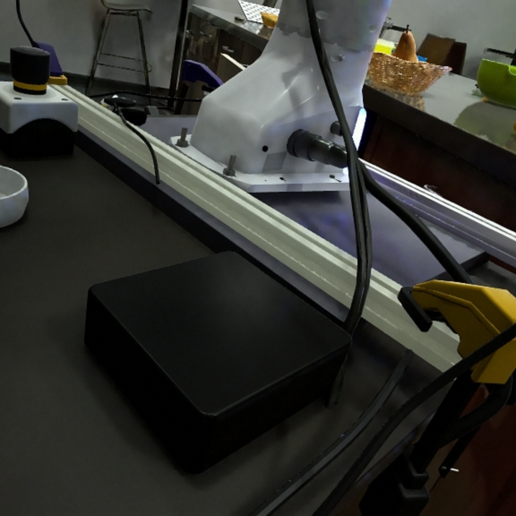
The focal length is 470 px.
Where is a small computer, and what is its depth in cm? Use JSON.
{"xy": [228, 325], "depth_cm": 26.0}
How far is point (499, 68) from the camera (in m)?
1.145
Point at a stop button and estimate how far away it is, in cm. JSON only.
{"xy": [14, 115], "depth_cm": 46.6}
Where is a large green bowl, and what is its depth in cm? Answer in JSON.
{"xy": [503, 90], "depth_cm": 115.6}
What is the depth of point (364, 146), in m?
1.011
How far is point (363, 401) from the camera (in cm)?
29.0
